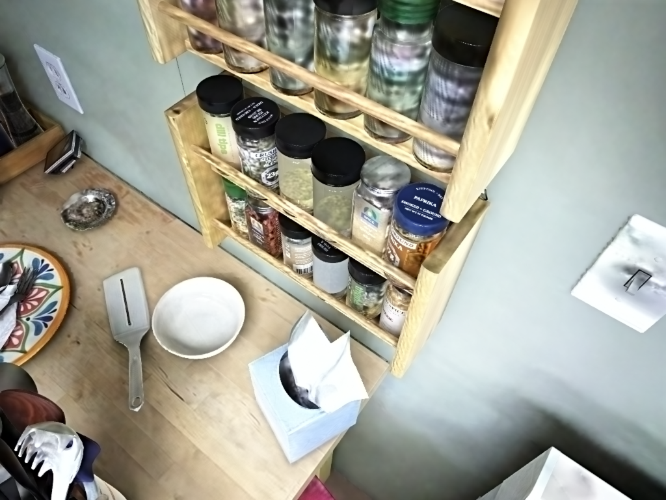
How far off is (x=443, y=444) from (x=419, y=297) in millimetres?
568

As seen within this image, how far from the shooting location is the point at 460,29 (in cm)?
29.4

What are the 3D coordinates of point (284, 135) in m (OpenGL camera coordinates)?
(-0.046, 0.108, -0.466)

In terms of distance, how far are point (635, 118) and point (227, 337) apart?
64.5 cm

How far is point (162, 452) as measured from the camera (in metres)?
0.711

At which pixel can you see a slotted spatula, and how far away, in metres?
[135, 286], 0.869 metres

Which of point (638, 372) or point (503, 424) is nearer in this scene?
point (638, 372)

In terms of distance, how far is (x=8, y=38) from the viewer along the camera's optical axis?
0.916 meters

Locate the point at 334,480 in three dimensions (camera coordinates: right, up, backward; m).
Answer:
(0.005, -0.719, -1.548)

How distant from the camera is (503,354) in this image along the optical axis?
60.1 centimetres

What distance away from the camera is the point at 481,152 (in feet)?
0.998

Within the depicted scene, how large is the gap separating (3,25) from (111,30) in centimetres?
37.8

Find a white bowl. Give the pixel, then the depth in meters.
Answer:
(188, 331), 0.818 meters

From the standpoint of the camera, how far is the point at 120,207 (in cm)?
97.8

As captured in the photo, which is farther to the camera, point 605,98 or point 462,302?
point 462,302

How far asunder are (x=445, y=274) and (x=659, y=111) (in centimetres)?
19.6

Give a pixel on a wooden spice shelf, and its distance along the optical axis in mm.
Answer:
(203, 196), 613 mm

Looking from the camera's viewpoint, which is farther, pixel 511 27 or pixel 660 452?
pixel 660 452

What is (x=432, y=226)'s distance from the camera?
409 mm

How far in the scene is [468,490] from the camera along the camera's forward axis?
97.3cm
